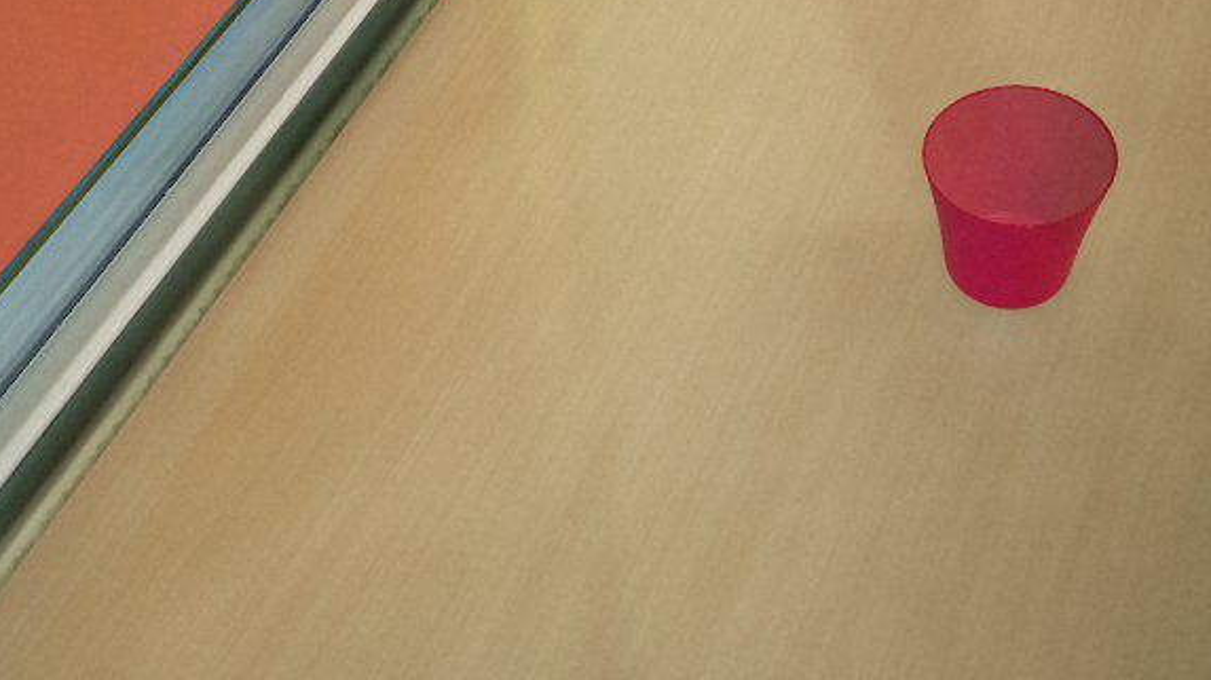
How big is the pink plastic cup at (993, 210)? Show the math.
True size ≈ 9.8 cm
Opposite edges: (957, 287), (1051, 91)
Apparent size = sqrt((1051 - 957)^2 + (287 - 91)^2) = 217 px
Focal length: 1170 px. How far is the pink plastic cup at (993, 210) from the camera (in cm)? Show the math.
Depth = focal length * true size / apparent size = 1170 * 9.8 / 217 = 52.8 cm
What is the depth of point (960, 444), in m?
0.504
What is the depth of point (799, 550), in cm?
49.1
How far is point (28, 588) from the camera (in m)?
0.563
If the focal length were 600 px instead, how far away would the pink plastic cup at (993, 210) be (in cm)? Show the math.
Depth = focal length * true size / apparent size = 600 * 9.8 / 217 = 27.1 cm
